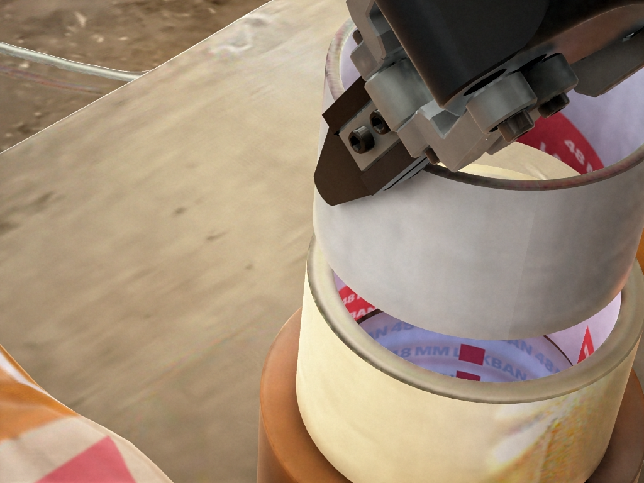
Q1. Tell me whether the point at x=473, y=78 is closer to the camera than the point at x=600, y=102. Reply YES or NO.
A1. YES

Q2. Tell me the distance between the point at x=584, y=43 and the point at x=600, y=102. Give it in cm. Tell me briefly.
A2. Best guess: 12.4 cm.

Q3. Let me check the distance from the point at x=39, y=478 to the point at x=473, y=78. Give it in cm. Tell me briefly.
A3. The distance is about 19.0 cm.

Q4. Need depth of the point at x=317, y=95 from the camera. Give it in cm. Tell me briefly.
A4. Around 67.4 cm.

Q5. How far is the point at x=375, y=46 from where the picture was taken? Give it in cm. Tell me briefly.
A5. Around 27.2 cm.

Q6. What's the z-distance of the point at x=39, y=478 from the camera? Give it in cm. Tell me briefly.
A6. Close to 37.5 cm.

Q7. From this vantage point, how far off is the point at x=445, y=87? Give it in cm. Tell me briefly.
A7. It's roughly 23.3 cm from the lens.

